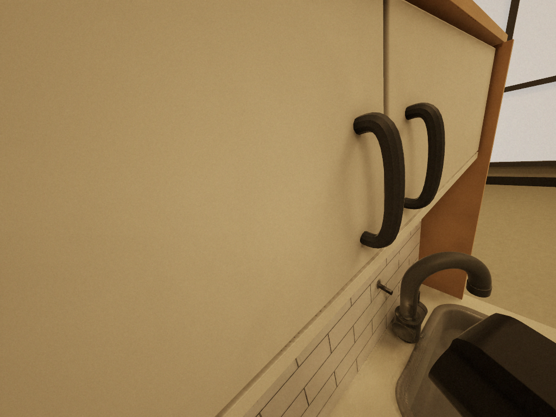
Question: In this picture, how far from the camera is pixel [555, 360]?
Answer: 3.5 in.

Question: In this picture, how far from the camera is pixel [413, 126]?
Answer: Estimated at 4.5 in.

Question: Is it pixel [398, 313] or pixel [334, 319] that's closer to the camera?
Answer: Pixel [334, 319], it seems.

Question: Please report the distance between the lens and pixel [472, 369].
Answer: Around 4.2 in.

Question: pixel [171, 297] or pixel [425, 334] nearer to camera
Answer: Pretty sure it's pixel [171, 297].

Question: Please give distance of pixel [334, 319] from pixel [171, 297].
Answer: ~9.1 in

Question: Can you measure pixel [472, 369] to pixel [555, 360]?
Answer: ~1.4 in

